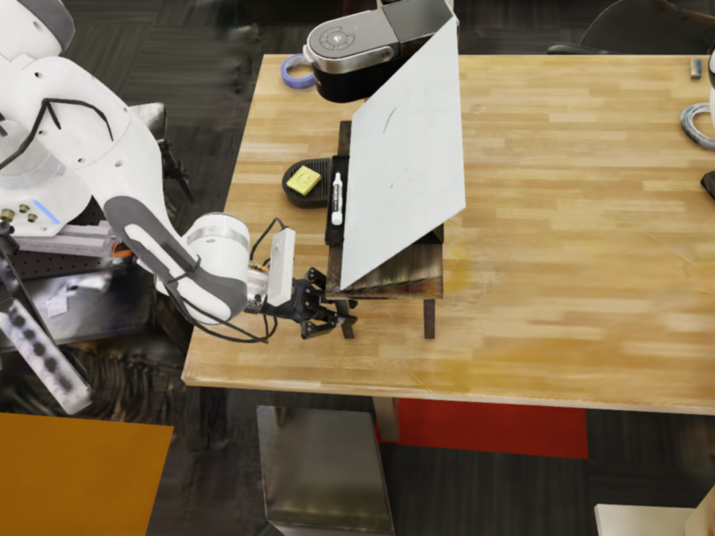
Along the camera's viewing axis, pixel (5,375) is 2.13 meters out.
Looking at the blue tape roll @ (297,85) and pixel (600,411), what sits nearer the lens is the blue tape roll @ (297,85).
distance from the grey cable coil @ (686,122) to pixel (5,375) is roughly 2.12 meters
